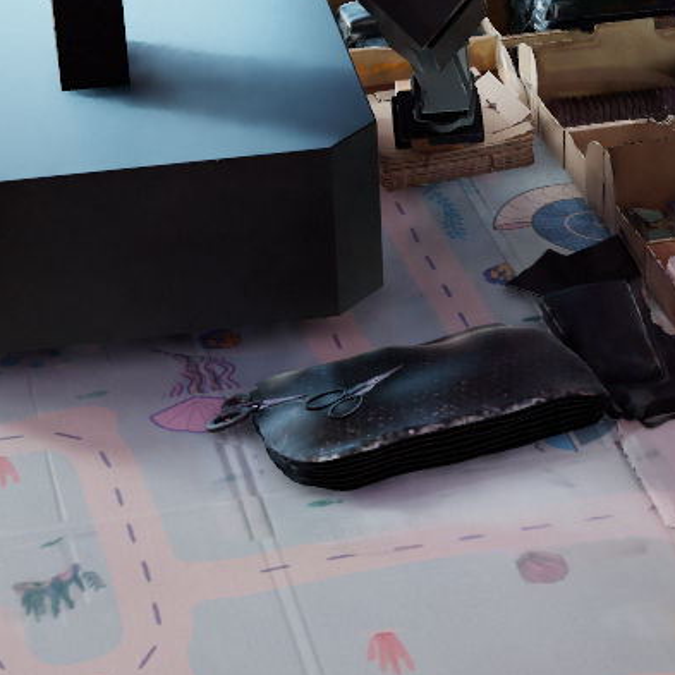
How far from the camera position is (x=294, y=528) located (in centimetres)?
258.3

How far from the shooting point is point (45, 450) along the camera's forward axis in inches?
107.84

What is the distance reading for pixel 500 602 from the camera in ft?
8.044

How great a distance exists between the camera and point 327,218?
2.838 m

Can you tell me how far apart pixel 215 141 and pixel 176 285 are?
16.7 cm

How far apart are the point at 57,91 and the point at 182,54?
17.1cm

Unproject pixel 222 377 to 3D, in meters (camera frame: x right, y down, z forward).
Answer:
(-0.129, 0.044, 2.861)

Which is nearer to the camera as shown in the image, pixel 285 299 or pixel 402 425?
pixel 402 425

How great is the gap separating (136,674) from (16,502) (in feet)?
1.115

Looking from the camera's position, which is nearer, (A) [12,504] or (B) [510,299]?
(A) [12,504]

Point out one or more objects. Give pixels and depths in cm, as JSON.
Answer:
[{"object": "scissors", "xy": [244, 414], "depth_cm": 274.1}]

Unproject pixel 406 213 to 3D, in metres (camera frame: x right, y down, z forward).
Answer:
(0.086, -0.155, 3.200)

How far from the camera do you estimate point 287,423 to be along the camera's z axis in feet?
8.854

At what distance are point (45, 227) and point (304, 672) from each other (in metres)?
0.668

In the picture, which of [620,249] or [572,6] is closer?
[620,249]

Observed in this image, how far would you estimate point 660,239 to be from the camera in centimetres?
303.1

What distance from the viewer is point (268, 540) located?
2566 millimetres

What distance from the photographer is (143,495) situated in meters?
2.651
